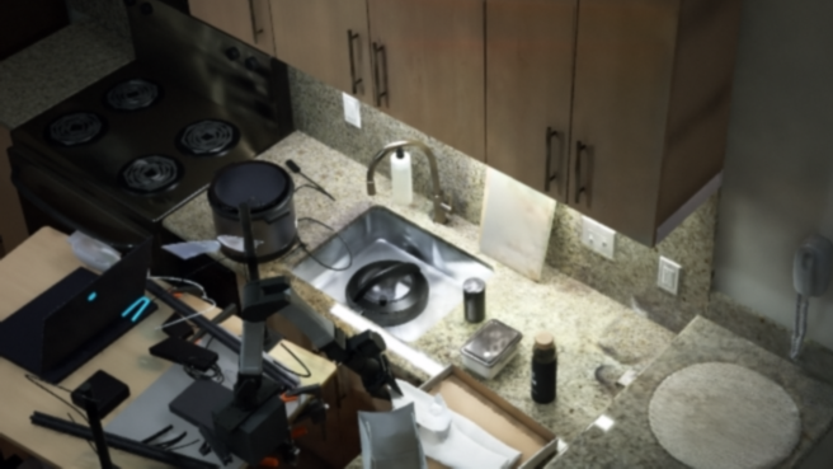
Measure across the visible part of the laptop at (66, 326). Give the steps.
True size ≈ 46.4 cm
Opposite edges: (14, 363), (148, 269)
Size in the image = √((148 − 14)² + (363 − 269)²) = 164 px
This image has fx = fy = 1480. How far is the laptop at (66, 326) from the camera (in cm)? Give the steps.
Distance = focal length × true size ÷ size in the image = 1480 × 46.4 ÷ 164 = 418.7 cm
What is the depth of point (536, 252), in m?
4.423
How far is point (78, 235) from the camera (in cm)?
475.6
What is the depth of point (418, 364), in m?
4.216
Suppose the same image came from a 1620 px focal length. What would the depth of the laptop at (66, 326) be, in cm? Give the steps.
Distance = focal length × true size ÷ size in the image = 1620 × 46.4 ÷ 164 = 458.3 cm
